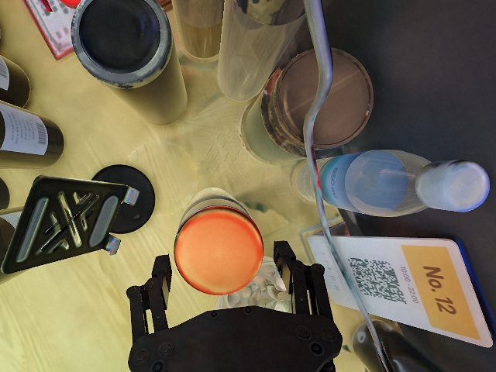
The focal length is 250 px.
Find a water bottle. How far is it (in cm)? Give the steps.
Pixel: (353, 175)
Edge pixels: (373, 150), (373, 215)
Span in the image = 215 − 150 = 65 px
True span ≈ 5.7 cm
Distance from the camera = focal length × true span / span in the image = 250 × 5.7 / 65 = 21.9 cm
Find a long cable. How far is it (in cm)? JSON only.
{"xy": [311, 5], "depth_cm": 10.4}
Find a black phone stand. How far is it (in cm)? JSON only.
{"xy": [111, 198], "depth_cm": 23.4}
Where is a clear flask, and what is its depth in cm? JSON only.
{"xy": [249, 57], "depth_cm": 22.4}
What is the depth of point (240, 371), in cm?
9.6
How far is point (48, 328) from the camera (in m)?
0.361
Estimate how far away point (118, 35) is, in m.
0.189
